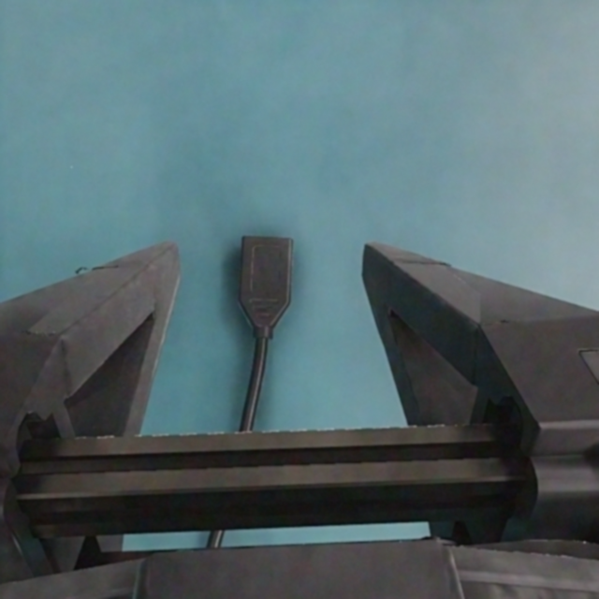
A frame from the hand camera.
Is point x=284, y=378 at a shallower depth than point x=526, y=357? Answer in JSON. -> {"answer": false}
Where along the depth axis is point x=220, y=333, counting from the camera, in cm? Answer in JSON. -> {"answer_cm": 20.4}
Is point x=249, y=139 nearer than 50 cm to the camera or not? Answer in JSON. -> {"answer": true}
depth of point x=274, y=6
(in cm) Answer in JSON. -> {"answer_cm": 23.0}
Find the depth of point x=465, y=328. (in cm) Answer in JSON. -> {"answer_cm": 10.0}
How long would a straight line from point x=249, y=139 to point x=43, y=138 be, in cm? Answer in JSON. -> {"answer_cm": 7.1}
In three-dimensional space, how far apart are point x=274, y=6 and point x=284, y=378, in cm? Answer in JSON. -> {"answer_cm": 13.7}
